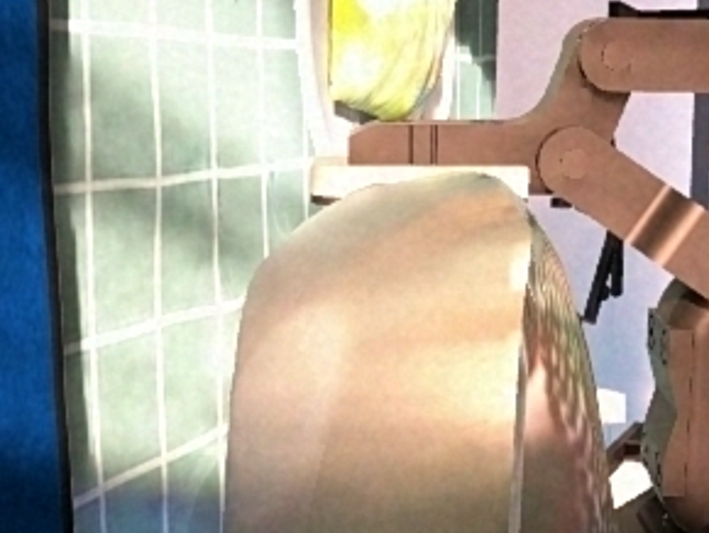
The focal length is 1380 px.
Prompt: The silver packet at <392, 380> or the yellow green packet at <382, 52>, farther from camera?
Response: yellow green packet

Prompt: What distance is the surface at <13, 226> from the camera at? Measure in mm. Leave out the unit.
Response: 375

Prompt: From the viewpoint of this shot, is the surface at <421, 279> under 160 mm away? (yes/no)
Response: Yes.

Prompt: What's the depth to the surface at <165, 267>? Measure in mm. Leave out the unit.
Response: 461

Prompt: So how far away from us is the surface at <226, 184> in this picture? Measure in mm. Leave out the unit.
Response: 497

